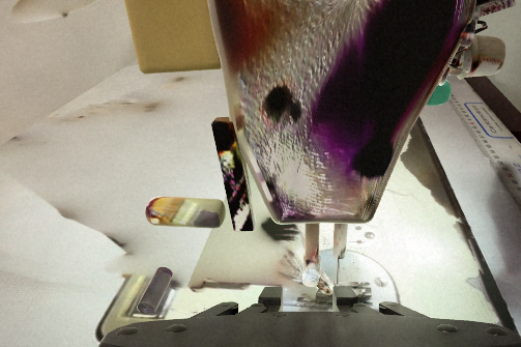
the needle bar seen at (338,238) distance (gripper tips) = 0.04 m
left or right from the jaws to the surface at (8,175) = left
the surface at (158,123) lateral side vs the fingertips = left
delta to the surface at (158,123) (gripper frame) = left by 0.15 m, up by 0.13 m, forward by 0.24 m
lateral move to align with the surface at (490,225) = right by 0.13 m
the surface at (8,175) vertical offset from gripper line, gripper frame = up by 0.07 m
